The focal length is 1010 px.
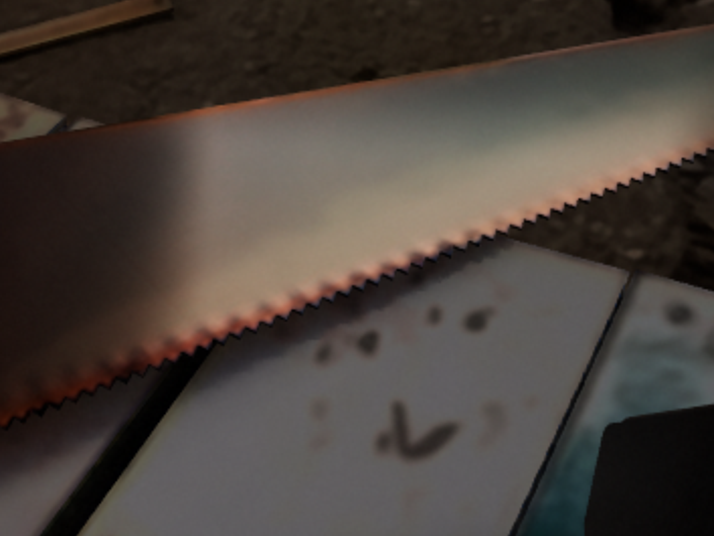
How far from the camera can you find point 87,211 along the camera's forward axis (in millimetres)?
264

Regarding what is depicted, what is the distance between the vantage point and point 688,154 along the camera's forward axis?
27.1 cm

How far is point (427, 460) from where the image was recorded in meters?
0.216

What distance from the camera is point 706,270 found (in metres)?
0.685

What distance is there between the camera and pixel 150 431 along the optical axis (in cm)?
23.1

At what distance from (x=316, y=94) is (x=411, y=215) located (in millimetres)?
58

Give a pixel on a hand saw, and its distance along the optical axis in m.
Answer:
(197, 229), 0.258 m

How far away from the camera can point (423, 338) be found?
238 mm

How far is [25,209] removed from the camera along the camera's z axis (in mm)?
266

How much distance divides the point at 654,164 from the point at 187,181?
0.404 feet

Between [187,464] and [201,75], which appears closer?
[187,464]

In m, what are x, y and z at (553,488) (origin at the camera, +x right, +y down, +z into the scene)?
(0.040, 0.045, 0.210)

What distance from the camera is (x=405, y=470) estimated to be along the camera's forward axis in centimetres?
21.4

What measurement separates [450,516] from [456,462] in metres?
0.013

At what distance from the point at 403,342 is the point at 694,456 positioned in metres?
0.176

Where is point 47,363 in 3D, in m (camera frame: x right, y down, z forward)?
(-0.072, 0.022, 0.229)

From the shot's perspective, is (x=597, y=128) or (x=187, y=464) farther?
(x=597, y=128)

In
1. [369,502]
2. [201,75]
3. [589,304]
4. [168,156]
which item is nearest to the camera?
[369,502]
